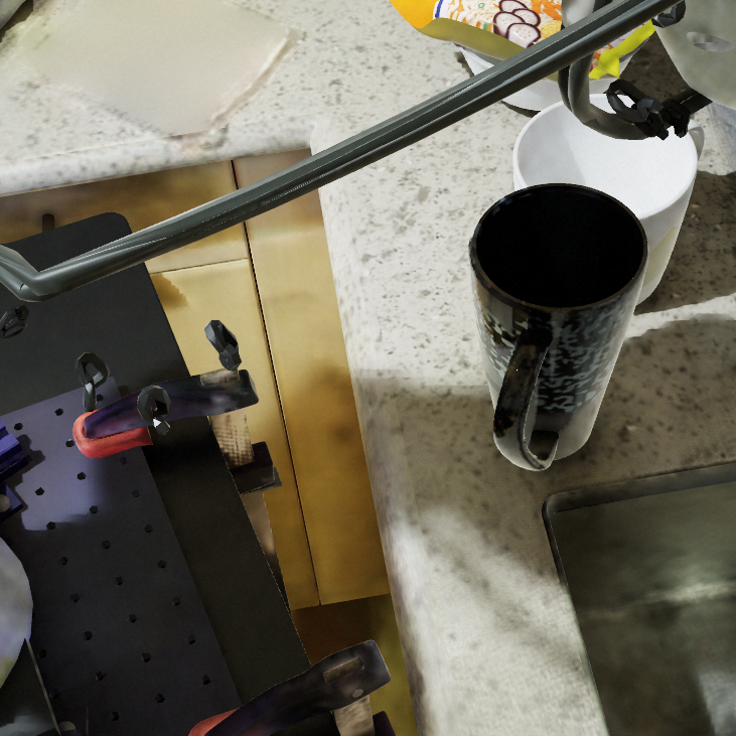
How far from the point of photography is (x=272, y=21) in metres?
1.08

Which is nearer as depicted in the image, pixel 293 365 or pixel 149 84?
pixel 149 84

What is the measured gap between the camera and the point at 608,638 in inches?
36.35

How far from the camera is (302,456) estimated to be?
1.38 metres

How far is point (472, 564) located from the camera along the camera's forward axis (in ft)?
2.58

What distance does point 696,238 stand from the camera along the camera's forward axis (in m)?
0.92

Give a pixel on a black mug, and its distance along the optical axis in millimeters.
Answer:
(553,315), 684 millimeters

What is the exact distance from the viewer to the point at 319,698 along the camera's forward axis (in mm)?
715

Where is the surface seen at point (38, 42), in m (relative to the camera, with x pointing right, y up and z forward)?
(-0.250, 0.247, 1.083)

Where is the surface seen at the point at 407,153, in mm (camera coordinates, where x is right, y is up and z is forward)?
(27, 148, 984)

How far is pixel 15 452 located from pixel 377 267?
25.8 centimetres

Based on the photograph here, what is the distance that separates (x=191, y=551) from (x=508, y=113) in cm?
39.5

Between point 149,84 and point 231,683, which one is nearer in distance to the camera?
point 231,683

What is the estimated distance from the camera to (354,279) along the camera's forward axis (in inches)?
36.13

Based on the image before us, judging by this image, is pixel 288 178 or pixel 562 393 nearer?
pixel 288 178

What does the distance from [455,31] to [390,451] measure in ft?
0.94

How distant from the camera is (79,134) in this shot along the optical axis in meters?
1.02

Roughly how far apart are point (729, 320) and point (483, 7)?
0.830ft
